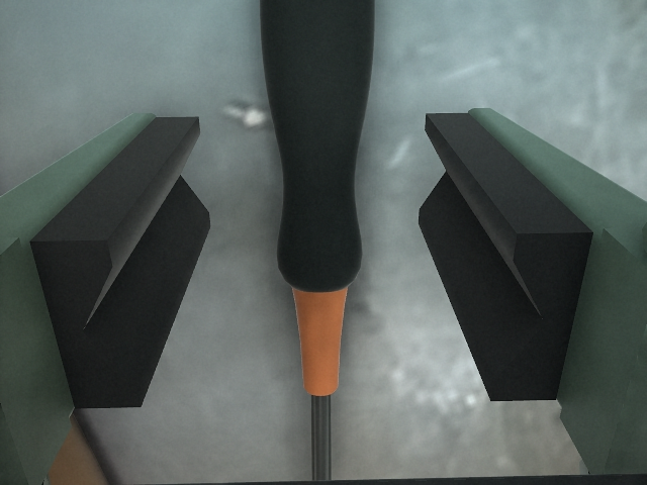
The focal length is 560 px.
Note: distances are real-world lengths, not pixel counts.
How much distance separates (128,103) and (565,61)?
0.342 ft

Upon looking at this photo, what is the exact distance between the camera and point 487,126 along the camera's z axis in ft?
0.293

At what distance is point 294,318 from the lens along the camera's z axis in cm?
14.0

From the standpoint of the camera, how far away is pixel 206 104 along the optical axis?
13.4 cm

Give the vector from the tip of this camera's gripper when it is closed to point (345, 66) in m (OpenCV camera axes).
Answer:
(0.006, -0.022, 0.007)

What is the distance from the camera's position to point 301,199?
119 mm

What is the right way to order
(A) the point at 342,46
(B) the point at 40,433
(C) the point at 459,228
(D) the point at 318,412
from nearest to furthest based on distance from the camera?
(B) the point at 40,433, (C) the point at 459,228, (A) the point at 342,46, (D) the point at 318,412

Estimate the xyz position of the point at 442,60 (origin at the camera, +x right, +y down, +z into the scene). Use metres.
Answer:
(0.028, -0.043, 0.133)

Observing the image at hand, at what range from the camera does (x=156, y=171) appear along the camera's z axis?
0.239 ft

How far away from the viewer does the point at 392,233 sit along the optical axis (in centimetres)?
13.8

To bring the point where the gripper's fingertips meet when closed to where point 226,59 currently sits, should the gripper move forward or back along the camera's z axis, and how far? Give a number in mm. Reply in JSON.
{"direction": "forward", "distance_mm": 28}

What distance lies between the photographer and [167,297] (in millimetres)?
78

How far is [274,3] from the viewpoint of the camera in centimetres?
11.1

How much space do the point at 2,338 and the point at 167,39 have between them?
100mm

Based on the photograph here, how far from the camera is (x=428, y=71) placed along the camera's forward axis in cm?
13.4

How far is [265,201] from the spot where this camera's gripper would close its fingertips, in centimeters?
3.5

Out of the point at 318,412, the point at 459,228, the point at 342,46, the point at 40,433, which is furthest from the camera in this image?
the point at 318,412

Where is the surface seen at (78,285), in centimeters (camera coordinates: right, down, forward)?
(-2.5, 0.4, 5.7)

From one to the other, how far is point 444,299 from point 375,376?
0.026 metres

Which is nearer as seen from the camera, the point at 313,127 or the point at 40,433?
the point at 40,433

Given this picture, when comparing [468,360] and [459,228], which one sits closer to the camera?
[459,228]

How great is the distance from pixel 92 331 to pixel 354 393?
9.2 cm

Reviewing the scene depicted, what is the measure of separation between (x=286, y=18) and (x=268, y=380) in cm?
8.5

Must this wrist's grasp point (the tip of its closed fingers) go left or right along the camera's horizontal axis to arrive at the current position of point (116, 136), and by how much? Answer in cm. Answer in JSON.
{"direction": "left", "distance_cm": 2.9}

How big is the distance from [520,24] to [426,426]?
10.1 centimetres

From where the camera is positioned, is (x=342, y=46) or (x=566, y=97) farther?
(x=566, y=97)

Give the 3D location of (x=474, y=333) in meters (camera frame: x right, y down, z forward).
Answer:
(0.019, 0.012, 0.071)
